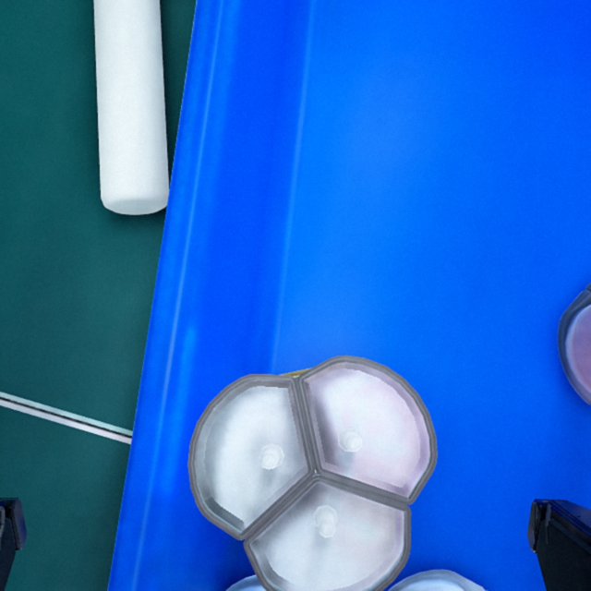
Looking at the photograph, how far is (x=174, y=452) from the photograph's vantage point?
13.4 centimetres

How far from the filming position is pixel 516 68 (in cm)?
17.1

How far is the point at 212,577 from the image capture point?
149 mm

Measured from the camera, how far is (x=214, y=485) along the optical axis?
100mm

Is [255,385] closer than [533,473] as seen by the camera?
Yes

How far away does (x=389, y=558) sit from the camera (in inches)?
3.83

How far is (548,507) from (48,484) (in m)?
0.13

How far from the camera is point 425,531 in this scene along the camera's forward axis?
6.09 inches

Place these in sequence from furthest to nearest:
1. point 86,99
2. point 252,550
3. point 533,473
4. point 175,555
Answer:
1. point 86,99
2. point 533,473
3. point 175,555
4. point 252,550

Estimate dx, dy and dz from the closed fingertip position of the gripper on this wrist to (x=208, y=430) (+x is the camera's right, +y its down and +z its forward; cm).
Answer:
(-1.1, -0.4, 2.6)

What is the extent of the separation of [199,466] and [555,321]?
0.322 ft

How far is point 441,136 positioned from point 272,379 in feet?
0.32

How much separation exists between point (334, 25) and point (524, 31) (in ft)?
0.15

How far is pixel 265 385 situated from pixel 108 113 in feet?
0.30

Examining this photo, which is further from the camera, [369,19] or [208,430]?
[369,19]

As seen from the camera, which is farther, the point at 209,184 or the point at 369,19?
the point at 369,19

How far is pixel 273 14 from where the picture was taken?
164mm

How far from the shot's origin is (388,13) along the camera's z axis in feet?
0.57

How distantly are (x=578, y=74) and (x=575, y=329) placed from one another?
0.07m

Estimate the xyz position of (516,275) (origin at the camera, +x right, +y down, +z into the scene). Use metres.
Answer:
(0.052, -0.005, 0.163)

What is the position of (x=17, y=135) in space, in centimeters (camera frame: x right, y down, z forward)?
(-7.1, -4.1, 17.8)

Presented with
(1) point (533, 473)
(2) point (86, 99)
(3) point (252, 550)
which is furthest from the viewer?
(2) point (86, 99)

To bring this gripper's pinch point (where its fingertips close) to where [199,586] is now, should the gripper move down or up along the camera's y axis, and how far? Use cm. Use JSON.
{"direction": "down", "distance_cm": 3.7}

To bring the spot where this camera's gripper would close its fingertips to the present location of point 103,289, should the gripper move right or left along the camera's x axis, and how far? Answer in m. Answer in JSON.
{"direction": "left", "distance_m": 0.045}

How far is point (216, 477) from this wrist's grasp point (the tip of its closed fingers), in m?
0.03

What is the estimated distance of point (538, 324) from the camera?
0.529ft

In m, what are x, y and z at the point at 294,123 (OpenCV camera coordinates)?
(0.000, -0.042, 0.170)
